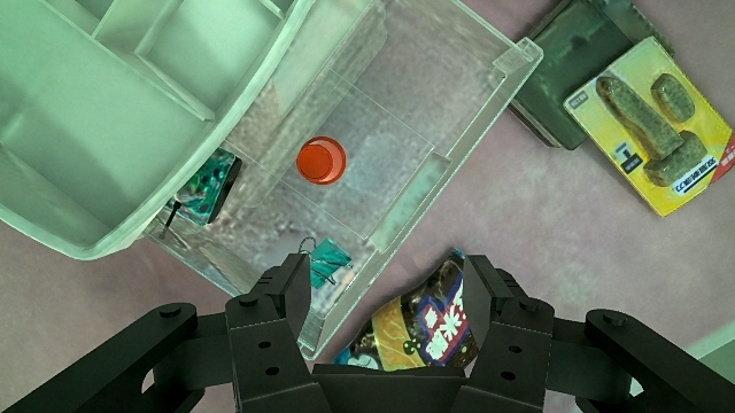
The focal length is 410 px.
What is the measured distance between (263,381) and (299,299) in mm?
65

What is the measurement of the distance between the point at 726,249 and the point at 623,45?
222 mm

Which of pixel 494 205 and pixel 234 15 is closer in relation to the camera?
pixel 234 15

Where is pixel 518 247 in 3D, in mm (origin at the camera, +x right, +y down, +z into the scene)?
(147, 40, 402)

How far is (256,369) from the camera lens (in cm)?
7.4

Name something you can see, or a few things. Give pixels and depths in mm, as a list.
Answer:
- teal binder clip (326, 255): 262 mm
- yellow blister package (667, 138): 351 mm

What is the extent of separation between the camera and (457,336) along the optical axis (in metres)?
0.393

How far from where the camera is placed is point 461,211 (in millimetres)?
400

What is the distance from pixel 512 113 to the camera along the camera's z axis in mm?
380

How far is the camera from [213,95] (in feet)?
0.679

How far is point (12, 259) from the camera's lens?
431 mm

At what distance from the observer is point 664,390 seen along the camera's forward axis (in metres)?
0.078

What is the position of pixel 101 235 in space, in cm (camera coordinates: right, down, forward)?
(-13.6, 1.5, 21.1)

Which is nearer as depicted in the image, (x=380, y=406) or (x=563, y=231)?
(x=380, y=406)

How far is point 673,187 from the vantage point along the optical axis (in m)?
0.380

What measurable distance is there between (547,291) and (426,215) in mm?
142

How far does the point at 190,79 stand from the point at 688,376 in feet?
0.718

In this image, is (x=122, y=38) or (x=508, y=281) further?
(x=122, y=38)
